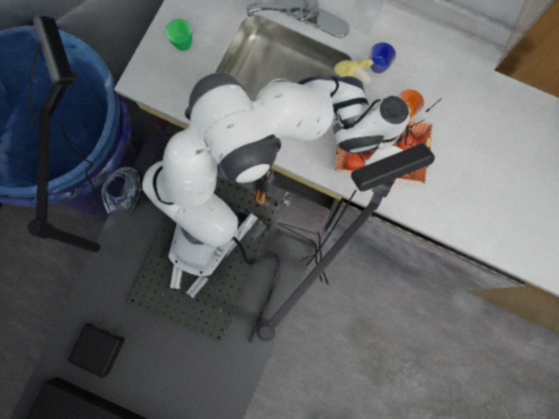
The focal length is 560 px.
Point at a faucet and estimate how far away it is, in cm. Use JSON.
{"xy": [316, 19], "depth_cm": 173.3}
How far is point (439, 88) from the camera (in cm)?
170.9
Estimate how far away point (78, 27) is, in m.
2.14
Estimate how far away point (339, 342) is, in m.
2.43
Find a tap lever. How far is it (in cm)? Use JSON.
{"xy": [310, 5], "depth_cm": 165.0}
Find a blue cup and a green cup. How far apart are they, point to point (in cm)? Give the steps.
Blue cup: at (383, 52), depth ≈ 169.8 cm
Green cup: at (175, 34), depth ≈ 172.5 cm
Offset across the image ≈ 64.2 cm
Depth offset = 172.5 − 169.8 = 2.7 cm
Distance = √(offset across the image² + depth offset²) = √(64.2² + 2.7²) = 64.3 cm
